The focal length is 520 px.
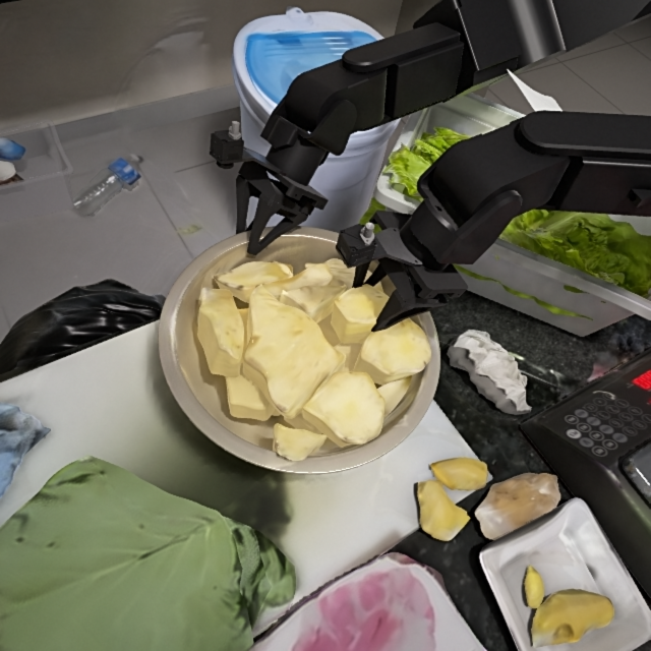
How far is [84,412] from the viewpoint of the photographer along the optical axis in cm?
59.8

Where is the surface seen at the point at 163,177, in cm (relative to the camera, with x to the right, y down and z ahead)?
(-65.6, -59.9, 210.4)

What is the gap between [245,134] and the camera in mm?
1421

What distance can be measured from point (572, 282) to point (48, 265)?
1.737 metres

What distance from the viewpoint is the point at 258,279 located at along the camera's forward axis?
591 millimetres

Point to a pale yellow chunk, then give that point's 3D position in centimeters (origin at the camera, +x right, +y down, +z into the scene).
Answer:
(345, 319), at (2.0, -0.6, 53.7)

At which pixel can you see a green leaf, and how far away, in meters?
(253,573), 0.516 meters

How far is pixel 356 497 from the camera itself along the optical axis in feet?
1.929

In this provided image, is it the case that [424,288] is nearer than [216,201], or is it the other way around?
[424,288]

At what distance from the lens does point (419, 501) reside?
58.5 centimetres

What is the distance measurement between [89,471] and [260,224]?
0.313 m

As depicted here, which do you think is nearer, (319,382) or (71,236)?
(319,382)

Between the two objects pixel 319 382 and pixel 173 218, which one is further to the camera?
pixel 173 218

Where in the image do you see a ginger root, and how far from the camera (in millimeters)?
(499,511), 584 millimeters

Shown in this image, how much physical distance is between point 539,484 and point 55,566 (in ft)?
1.700

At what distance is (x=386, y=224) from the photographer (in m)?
0.498

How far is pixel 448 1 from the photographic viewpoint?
1.966 feet

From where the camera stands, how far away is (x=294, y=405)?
51.7cm

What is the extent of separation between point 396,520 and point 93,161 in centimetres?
203.0

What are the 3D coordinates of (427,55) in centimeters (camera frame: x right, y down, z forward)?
(11.4, -30.2, 58.2)
